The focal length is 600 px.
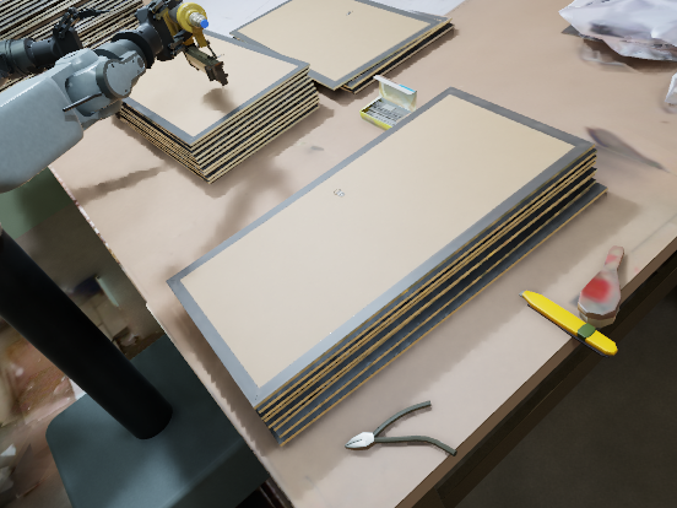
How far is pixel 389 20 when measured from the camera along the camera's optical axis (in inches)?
56.51

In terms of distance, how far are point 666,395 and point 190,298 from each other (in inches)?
52.33

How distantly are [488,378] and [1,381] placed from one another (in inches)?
93.54

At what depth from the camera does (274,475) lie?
28.72 inches

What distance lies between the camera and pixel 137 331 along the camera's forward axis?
7.984 feet

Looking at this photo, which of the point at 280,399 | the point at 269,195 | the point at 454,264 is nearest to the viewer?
the point at 280,399

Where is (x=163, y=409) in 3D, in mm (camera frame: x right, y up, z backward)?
(-489, -435, -1700)

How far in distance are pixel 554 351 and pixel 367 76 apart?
2.571ft

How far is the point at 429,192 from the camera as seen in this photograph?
869 mm

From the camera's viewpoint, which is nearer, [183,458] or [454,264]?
[454,264]

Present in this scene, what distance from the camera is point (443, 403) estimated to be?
2.374ft

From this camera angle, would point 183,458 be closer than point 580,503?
No

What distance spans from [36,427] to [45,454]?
6.02 inches

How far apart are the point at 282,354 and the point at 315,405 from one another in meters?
0.078

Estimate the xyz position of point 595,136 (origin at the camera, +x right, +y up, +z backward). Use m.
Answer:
(0.419, 0.191, -0.972)

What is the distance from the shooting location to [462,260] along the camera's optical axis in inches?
30.84

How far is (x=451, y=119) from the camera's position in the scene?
3.196 ft

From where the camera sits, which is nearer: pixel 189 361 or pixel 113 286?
pixel 189 361

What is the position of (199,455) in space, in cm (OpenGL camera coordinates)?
(-36.9, -53.5, -160.5)

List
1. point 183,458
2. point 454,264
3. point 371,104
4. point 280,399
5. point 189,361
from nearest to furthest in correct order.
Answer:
1. point 280,399
2. point 454,264
3. point 189,361
4. point 371,104
5. point 183,458

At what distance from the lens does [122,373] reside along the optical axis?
1.558 metres

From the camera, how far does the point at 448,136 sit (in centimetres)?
94.6

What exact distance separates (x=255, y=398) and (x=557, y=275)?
1.400 ft
